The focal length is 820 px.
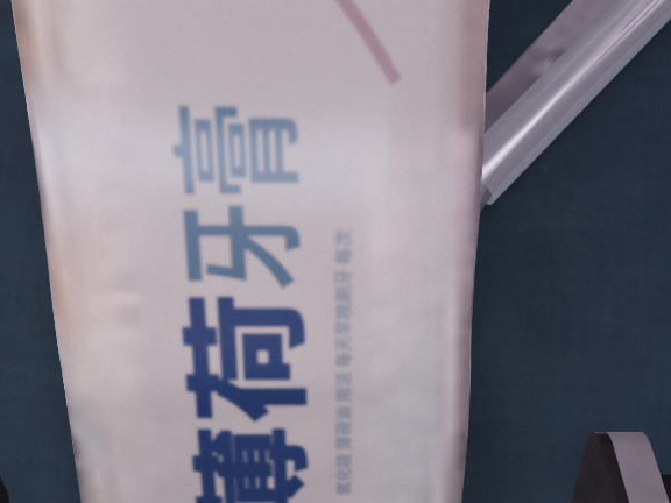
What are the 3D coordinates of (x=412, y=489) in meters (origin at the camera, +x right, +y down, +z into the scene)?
(0.012, 0.037, 0.127)

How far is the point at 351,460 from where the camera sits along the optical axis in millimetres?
125

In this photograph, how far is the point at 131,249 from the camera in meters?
0.114

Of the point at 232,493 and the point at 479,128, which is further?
the point at 232,493

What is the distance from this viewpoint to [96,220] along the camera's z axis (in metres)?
0.112

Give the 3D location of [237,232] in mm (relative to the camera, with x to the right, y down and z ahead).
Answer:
(-13, -3, 112)

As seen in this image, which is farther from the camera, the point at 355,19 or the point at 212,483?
the point at 212,483

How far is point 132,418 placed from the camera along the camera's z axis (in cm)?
12.3

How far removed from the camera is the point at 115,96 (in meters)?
0.106

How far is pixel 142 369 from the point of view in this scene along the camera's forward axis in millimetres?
120

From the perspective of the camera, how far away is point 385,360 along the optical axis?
119mm

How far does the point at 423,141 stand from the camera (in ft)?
0.353

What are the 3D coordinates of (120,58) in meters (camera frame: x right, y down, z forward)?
(-0.027, -0.024, 0.105)

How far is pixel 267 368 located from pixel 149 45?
0.048m

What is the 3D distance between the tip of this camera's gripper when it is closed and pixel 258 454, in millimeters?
6

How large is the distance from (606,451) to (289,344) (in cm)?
4.6

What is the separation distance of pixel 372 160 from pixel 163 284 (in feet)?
0.112

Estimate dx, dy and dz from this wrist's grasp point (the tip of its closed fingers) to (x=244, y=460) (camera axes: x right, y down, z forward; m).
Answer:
(-0.007, 0.004, 0.002)

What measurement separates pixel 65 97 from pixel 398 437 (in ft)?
0.221

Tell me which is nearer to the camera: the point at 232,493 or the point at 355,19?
the point at 355,19

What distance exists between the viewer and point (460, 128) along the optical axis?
0.107 meters

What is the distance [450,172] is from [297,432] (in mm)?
46

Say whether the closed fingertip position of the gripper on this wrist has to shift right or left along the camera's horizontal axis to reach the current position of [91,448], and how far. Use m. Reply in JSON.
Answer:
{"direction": "left", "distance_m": 0.030}
